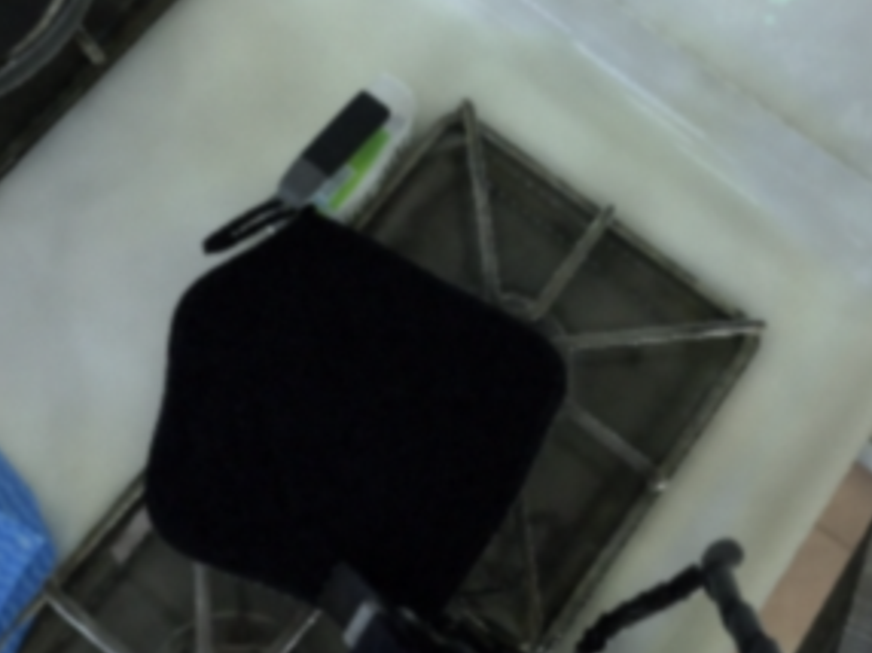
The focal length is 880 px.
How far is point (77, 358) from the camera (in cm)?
47.4
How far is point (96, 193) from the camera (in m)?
0.496
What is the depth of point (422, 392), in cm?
40.2
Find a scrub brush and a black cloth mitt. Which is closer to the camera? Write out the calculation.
Scrub brush: at (367, 160), depth ≈ 47.5 cm
Black cloth mitt: at (339, 364), depth ≈ 39.8 cm
Depths: 39.8 < 47.5
Closer: black cloth mitt
